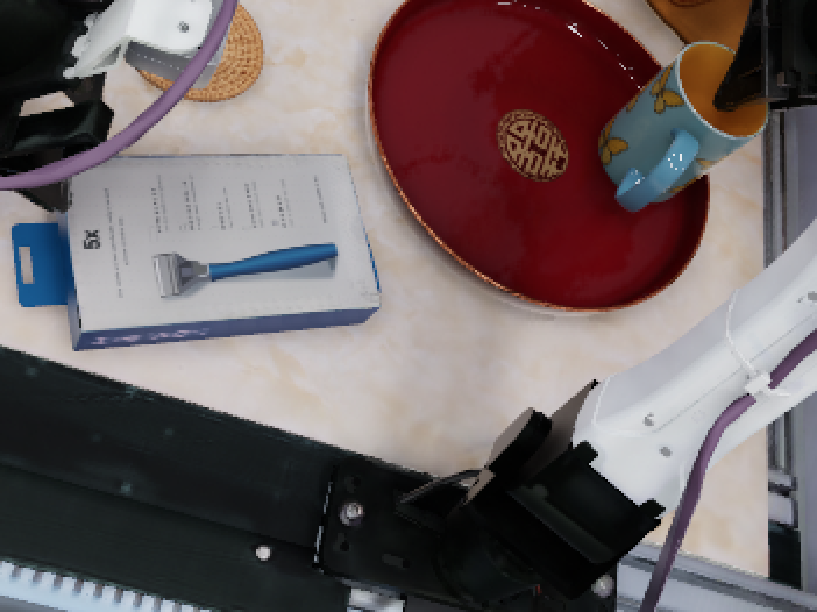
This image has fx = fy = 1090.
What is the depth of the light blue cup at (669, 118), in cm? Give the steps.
Real size ≈ 8.2 cm
Edges: (645, 86), (709, 171)
Size in pixels = √((709 - 645)² + (171 - 86)²) = 106 px
Distance = focal length · real size / size in pixels = 1090 · 8.2 / 106 = 84.3 cm
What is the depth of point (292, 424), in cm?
68.4
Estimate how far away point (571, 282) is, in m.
0.824
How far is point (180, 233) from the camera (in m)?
0.671
